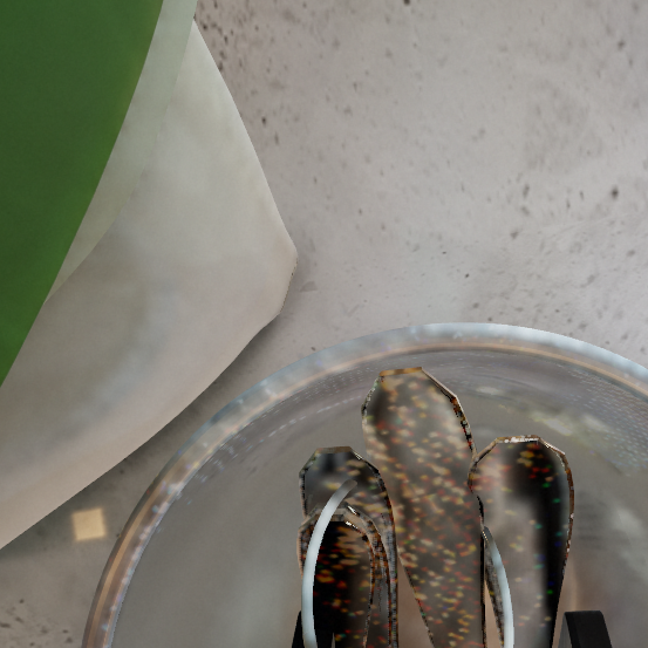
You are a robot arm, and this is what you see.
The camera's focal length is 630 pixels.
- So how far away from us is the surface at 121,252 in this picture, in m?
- 0.080 metres
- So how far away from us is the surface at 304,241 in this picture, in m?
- 0.246 metres
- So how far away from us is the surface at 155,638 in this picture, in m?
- 0.191 metres
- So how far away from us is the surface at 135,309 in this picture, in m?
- 0.094 metres
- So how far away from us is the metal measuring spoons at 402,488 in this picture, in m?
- 0.094 metres
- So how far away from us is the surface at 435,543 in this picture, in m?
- 0.099 metres
